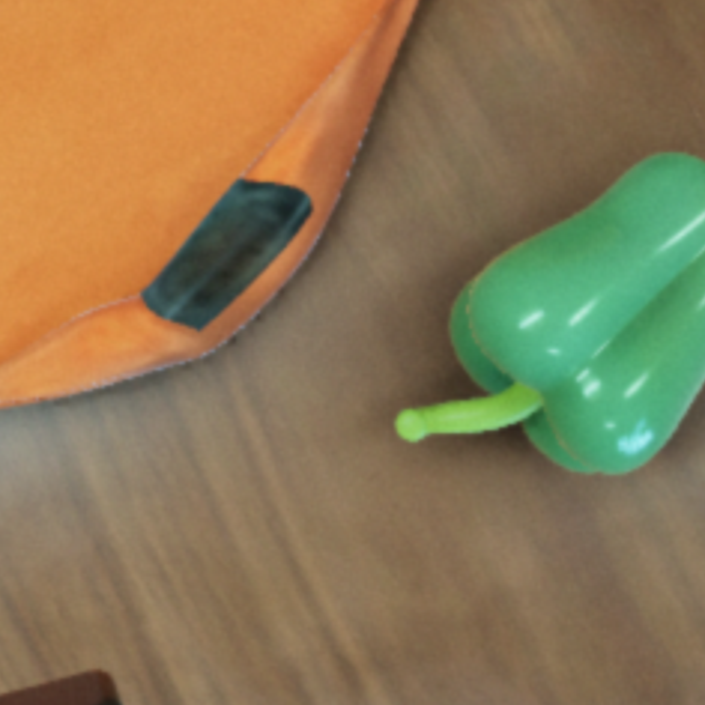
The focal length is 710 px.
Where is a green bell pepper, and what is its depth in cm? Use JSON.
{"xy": [598, 288], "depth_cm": 10.7}
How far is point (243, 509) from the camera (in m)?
0.146
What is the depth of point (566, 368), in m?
0.107
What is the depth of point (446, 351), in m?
0.150
